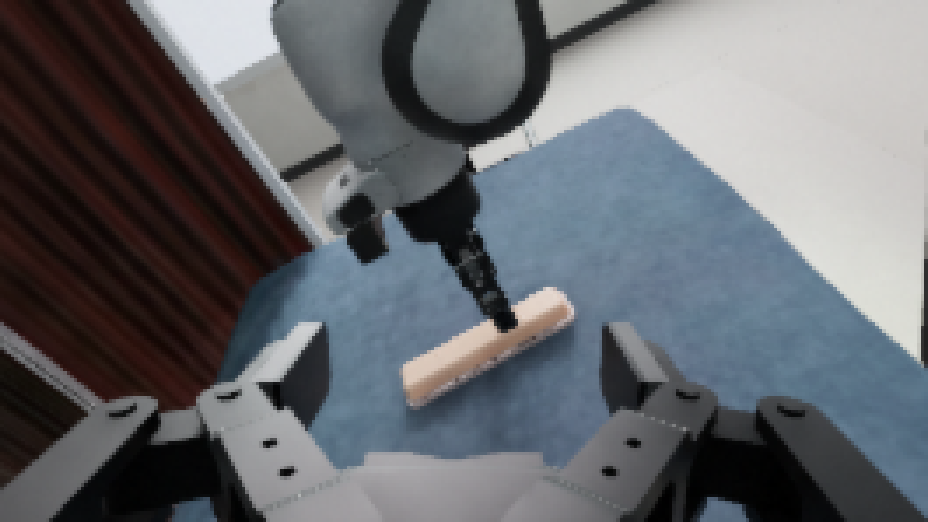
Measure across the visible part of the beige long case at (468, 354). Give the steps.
Actual size ≈ 19.4 cm
Edge pixels: (403, 390), (567, 301)
Apparent size = sqrt((567 - 403)^2 + (390 - 301)^2) = 187 px
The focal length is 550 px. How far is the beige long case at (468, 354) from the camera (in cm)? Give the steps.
Distance = focal length * actual size / apparent size = 550 * 19.4 / 187 = 57.1 cm
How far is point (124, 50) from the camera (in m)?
0.753
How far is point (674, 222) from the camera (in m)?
0.631
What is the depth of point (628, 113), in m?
0.870
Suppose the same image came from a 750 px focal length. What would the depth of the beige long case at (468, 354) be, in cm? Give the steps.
Distance = focal length * actual size / apparent size = 750 * 19.4 / 187 = 77.8 cm
